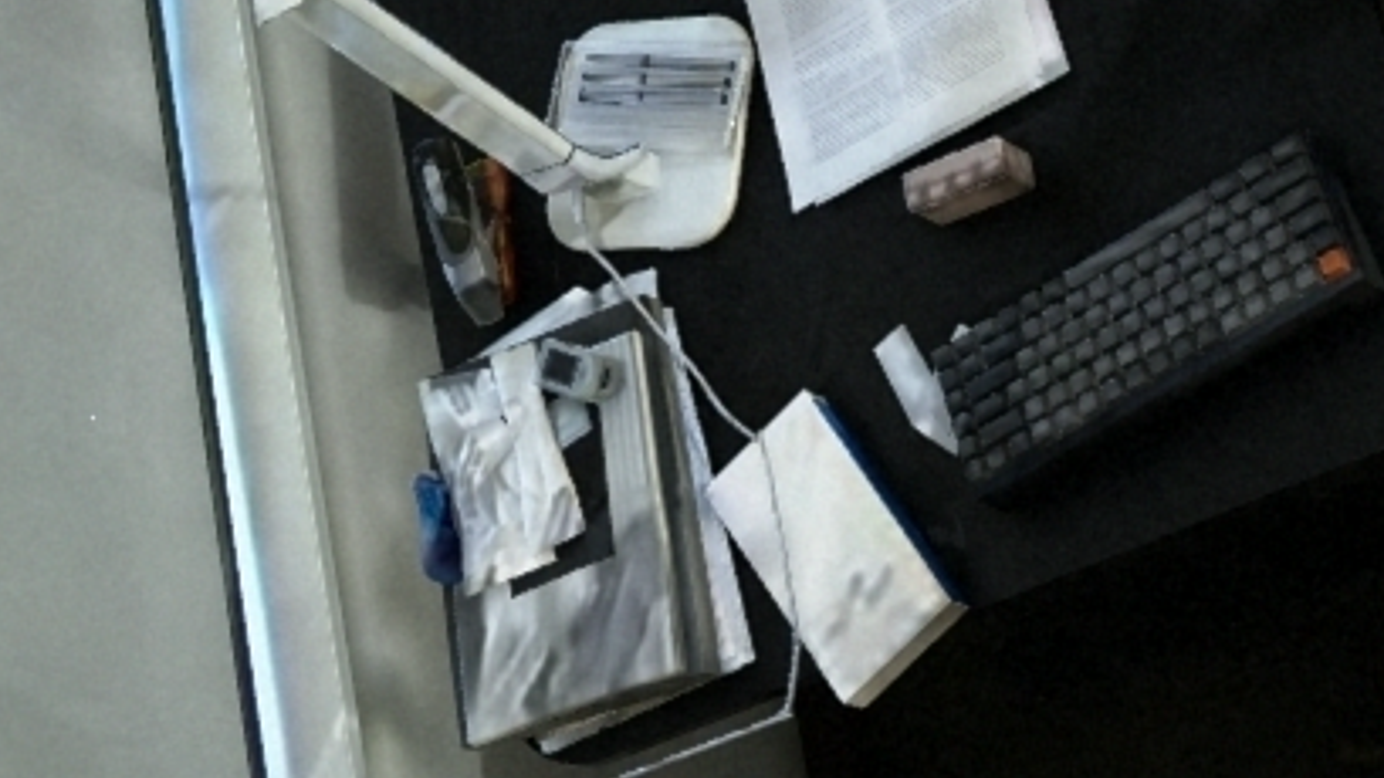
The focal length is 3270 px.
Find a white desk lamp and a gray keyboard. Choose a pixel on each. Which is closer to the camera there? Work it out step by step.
White desk lamp: pixel (671, 191), depth ≈ 243.6 cm
Gray keyboard: pixel (1199, 309), depth ≈ 212.2 cm
Comparison: 212.2 < 243.6
Answer: gray keyboard
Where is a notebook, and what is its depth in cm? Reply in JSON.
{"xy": [698, 617], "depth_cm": 232.3}
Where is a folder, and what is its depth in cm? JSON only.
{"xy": [573, 644], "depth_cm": 236.9}
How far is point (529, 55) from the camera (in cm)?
255.2
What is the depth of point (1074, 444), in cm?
216.2
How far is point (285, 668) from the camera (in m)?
2.522
